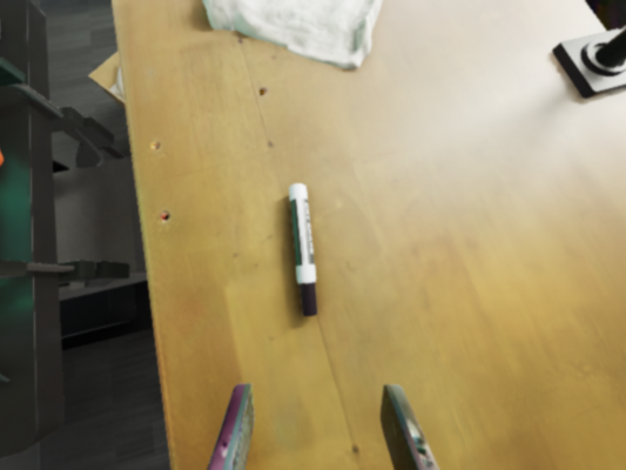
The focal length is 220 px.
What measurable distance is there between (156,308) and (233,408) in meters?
0.165

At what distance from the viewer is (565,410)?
0.190 meters

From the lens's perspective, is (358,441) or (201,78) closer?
(358,441)

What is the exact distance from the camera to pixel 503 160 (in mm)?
241

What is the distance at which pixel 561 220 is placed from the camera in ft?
0.750

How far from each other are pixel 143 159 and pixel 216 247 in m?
0.125

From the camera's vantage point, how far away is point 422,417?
182 mm

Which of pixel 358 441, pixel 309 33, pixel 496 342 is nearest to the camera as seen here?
pixel 358 441

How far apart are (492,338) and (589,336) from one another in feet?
0.291

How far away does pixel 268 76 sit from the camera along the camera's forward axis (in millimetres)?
251

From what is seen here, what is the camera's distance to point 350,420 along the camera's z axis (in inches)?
7.05

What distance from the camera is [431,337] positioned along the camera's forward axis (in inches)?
7.75

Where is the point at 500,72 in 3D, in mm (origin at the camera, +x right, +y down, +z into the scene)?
(223, -194, 268)

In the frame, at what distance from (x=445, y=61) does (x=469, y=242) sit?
222mm

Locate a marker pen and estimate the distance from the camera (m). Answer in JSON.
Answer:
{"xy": [305, 246], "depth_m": 0.192}

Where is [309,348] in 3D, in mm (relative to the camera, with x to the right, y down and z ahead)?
(-5, 100, 189)

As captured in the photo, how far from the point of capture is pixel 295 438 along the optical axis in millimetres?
174

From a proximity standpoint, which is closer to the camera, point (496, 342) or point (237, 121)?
point (496, 342)
